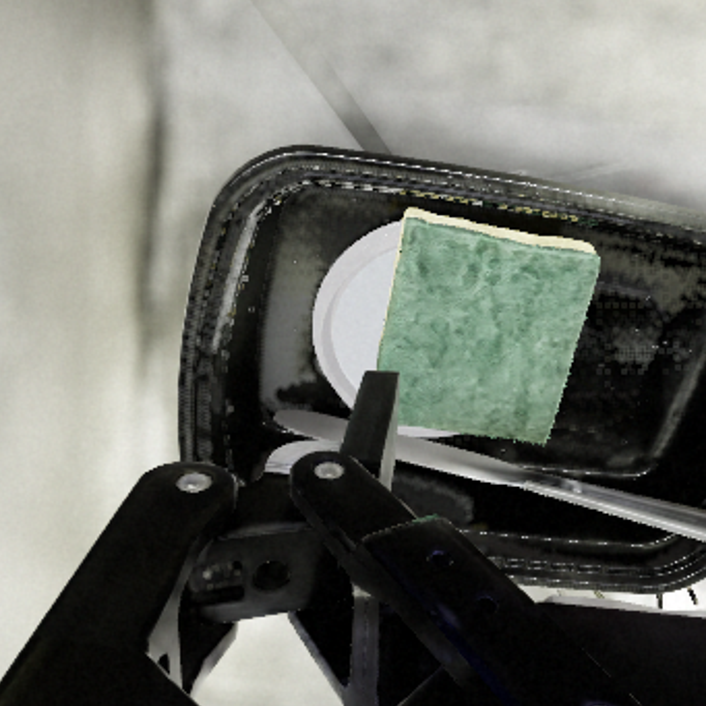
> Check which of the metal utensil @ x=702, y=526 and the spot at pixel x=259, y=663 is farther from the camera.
The farther one is the spot at pixel x=259, y=663.
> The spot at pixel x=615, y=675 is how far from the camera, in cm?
The camera is 8.6 centimetres from the spot at pixel x=615, y=675.
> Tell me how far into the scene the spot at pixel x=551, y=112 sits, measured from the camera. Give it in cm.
That's 27.3 centimetres.
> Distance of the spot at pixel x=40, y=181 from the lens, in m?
About 0.228 metres from the camera.
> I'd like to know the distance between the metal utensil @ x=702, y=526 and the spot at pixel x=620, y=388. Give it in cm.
The distance is about 6.4 centimetres.
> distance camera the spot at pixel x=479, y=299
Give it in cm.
Its depth is about 26.6 centimetres.
